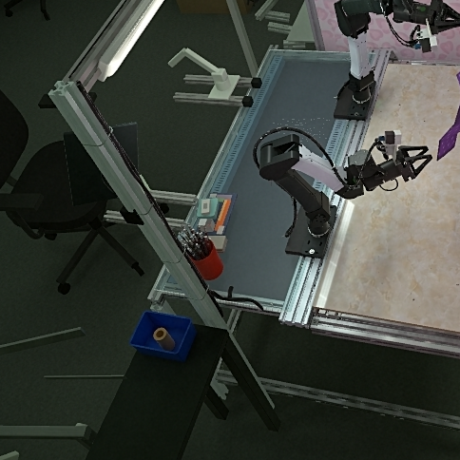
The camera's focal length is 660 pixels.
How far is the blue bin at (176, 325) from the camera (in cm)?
200.3
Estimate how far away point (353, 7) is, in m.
2.104
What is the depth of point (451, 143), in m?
2.076
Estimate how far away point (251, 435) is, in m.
2.528
